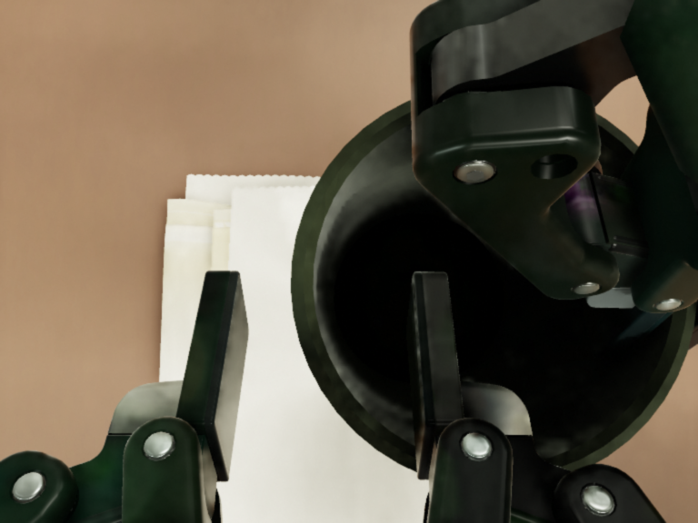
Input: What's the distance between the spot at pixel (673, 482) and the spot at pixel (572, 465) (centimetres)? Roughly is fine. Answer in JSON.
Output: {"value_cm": 36}
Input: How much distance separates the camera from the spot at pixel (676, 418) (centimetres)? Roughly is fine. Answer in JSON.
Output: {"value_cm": 44}
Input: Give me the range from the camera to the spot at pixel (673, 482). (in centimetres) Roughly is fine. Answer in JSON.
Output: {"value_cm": 44}
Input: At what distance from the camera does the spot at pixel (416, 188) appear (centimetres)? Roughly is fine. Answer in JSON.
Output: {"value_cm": 24}
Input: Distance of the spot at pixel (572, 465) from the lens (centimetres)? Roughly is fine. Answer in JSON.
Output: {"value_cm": 14}
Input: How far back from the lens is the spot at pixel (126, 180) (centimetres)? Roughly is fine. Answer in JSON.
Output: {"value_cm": 45}
